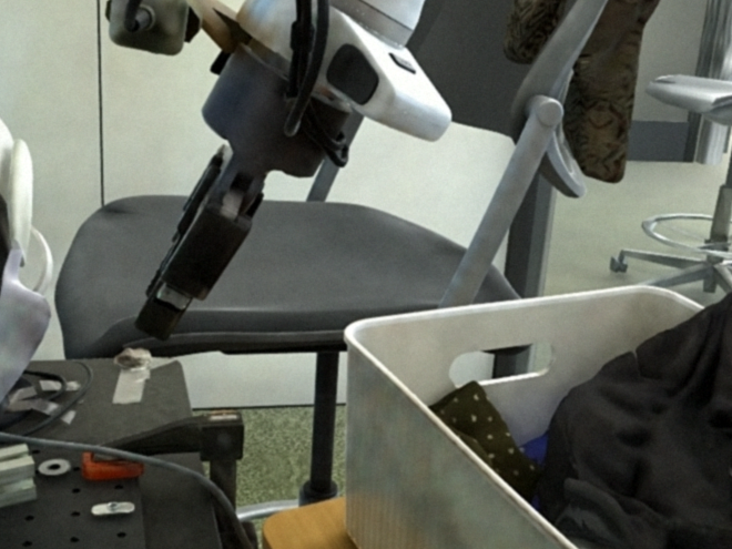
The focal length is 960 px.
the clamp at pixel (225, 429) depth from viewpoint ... 24.1 inches.
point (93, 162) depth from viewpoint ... 83.0 inches.
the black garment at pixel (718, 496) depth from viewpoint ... 24.5 inches.
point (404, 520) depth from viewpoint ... 23.5 inches.
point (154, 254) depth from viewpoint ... 43.6 inches.
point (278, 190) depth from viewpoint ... 87.1 inches.
